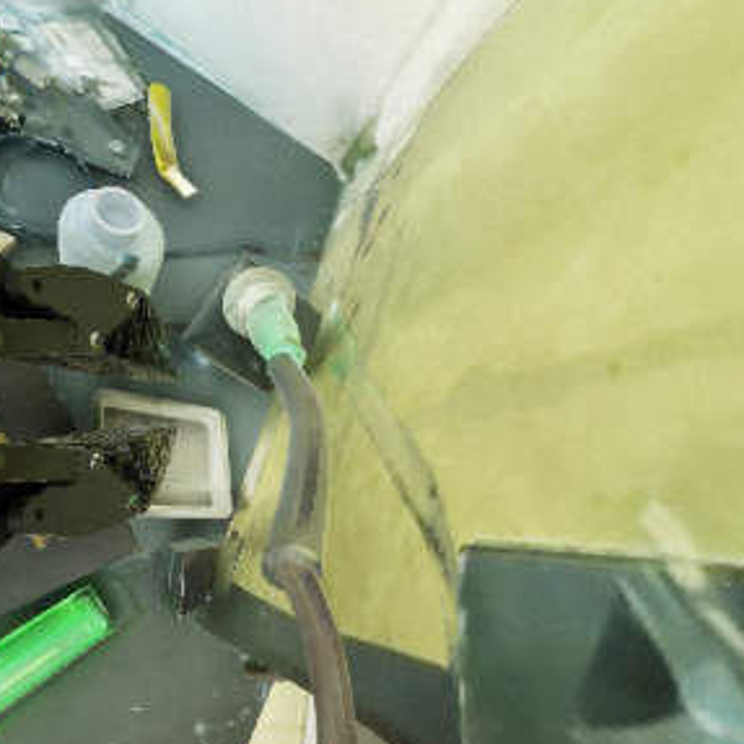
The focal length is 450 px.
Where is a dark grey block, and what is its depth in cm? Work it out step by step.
Location: (193, 556)
Endpoints: (186, 613), (192, 539)
Size in pixels = sqrt((192 - 186)**2 + (613 - 539)**2) = 74 px
Actual size ~ 3.1 cm
Depth = focal length * actual size / size in pixels = 450 * 3.1 / 74 = 18.9 cm
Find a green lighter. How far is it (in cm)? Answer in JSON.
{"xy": [27, 659], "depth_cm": 17.7}
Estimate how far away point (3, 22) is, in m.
0.213
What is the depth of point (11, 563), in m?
0.164
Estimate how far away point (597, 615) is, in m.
0.062
